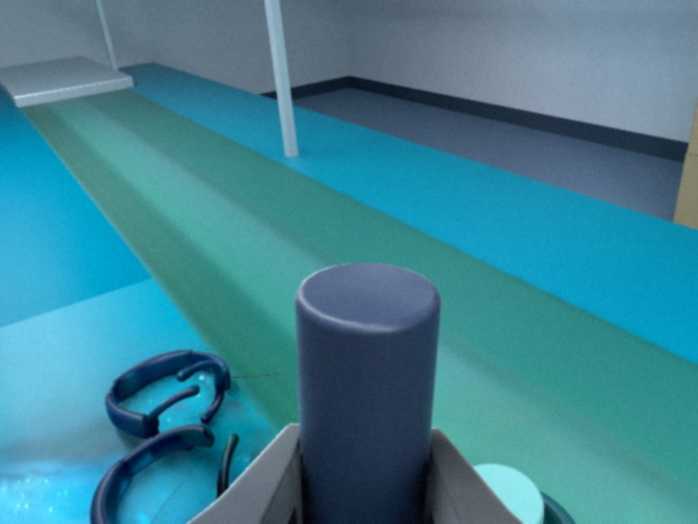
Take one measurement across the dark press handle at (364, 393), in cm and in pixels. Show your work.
True size ~ 2.1 cm
Endpoints: (298, 393), (434, 393)
Size in the image = 434 - 298 = 136 px
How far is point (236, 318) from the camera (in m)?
0.964
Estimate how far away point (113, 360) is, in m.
0.880
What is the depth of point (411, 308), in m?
0.082
